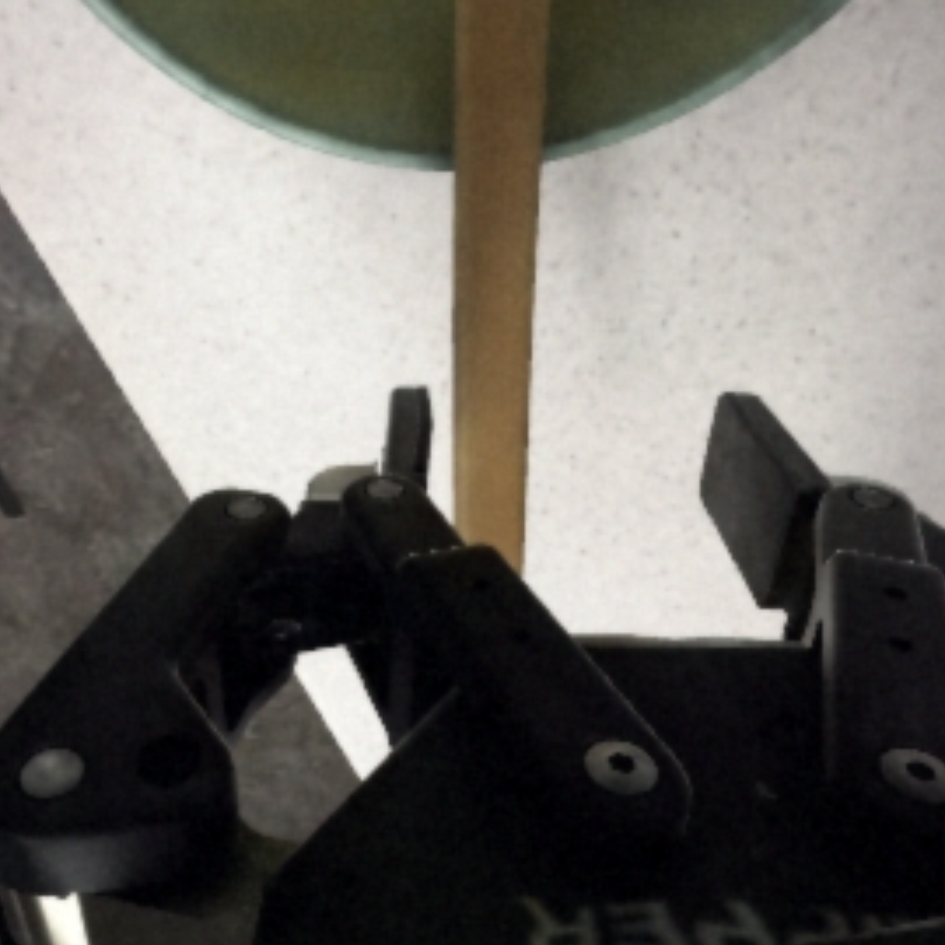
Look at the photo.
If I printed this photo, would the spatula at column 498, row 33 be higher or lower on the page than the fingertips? higher
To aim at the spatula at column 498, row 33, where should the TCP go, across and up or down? 14 mm left / 64 mm up
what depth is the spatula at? 164 mm
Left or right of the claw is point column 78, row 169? left
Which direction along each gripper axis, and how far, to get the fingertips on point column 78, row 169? 124 mm left / 21 mm up / 123 mm forward
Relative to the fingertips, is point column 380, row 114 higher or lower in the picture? higher
